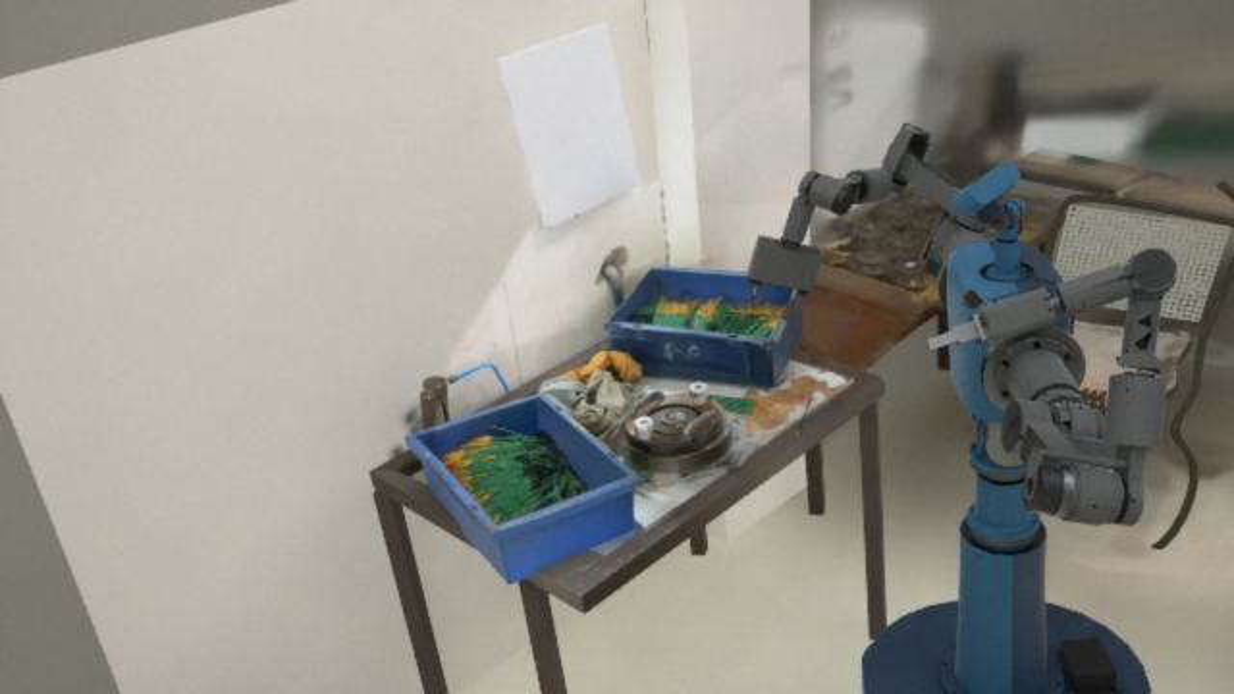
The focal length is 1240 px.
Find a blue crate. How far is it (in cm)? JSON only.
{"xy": [531, 534], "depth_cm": 228.2}
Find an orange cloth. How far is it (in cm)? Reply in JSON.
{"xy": [621, 367], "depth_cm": 286.8}
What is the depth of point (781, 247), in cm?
256.4
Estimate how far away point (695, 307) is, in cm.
305.8
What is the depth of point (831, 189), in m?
2.456
